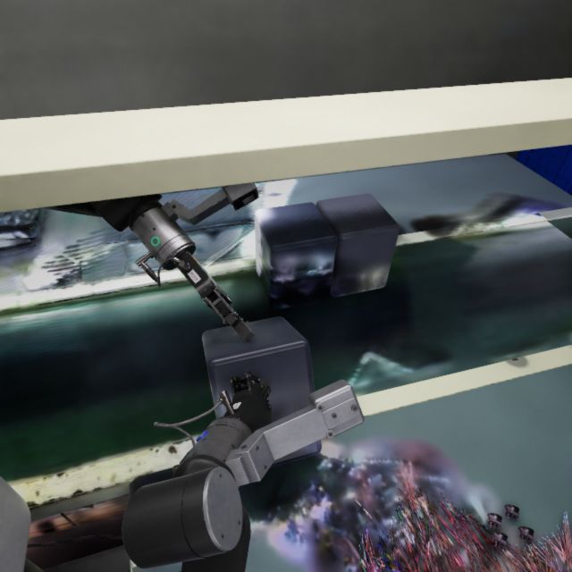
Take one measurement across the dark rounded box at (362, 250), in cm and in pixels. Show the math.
Physical span ≈ 23.6 cm
Edges: (353, 195), (370, 290)
Span in the image = √((370 - 353)² + (290 - 195)²) = 97 px
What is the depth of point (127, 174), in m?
0.524
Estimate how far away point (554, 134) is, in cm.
68.1
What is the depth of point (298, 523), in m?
0.631
